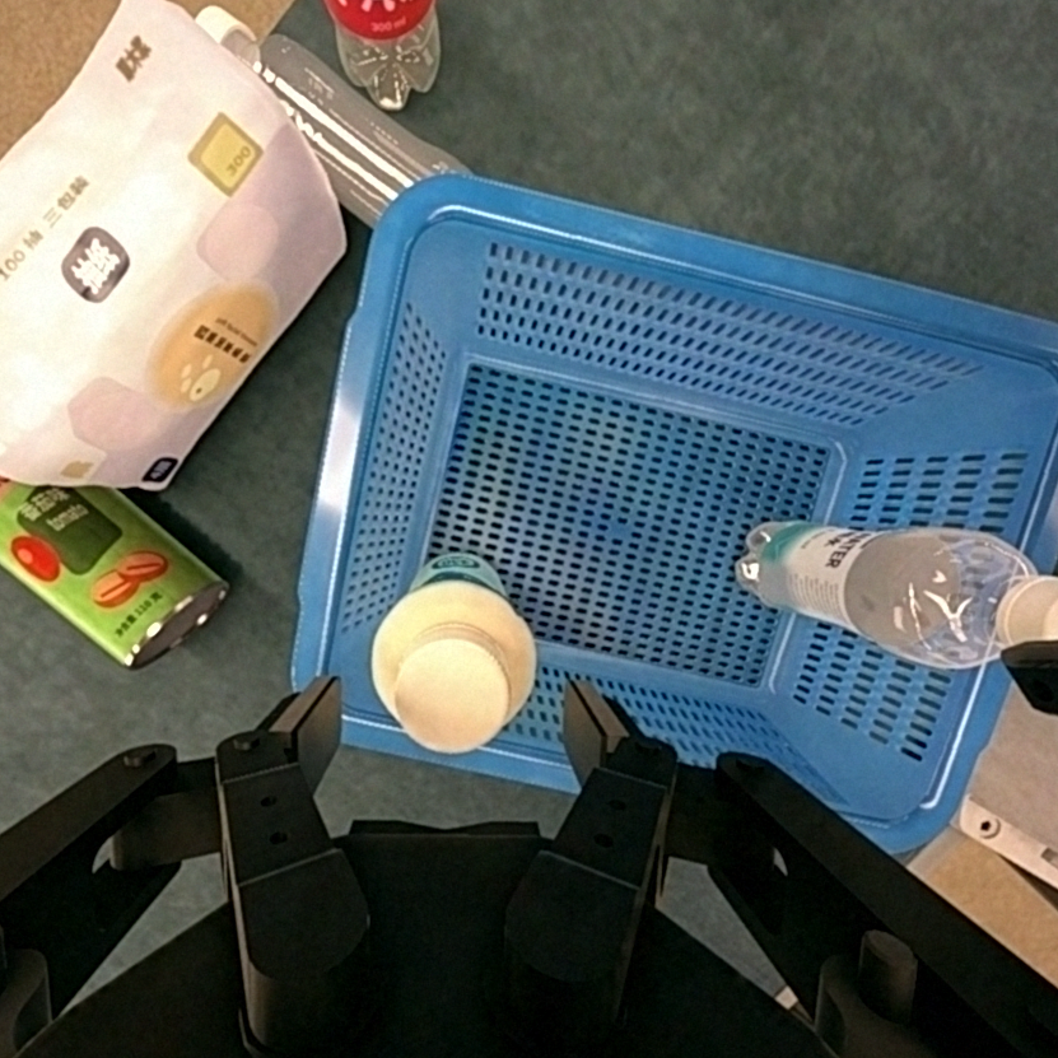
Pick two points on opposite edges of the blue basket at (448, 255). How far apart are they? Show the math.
Actual span ≈ 25.9 cm
Edge pixels: (637, 719), (755, 245)
Span in pixels = √((755 - 637)² + (719 - 245)²) = 488 px
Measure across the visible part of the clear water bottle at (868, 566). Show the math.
Actual span ≈ 13.2 cm
Edge pixels: (760, 525), (996, 615)
Span in pixels = √((996 - 760)² + (615 - 525)²) = 253 px
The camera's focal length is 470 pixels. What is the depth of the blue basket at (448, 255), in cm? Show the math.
Depth = focal length × actual span / span in pixels = 470 × 25.9 / 488 = 24.9 cm
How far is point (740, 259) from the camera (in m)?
0.21
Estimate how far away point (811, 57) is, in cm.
29.2
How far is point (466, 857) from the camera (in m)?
0.07
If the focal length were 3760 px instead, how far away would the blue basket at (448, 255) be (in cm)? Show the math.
Depth = focal length × actual span / span in pixels = 3760 × 25.9 / 488 = 199.6 cm
